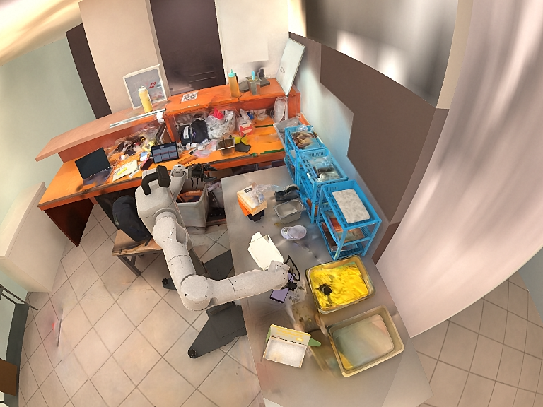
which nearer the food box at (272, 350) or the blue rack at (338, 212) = the food box
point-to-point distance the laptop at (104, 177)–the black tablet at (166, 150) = 71.1 centimetres
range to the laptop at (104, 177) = 189.6 centimetres
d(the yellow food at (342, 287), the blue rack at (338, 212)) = 38.2 centimetres
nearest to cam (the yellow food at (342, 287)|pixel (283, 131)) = the yellow food at (342, 287)
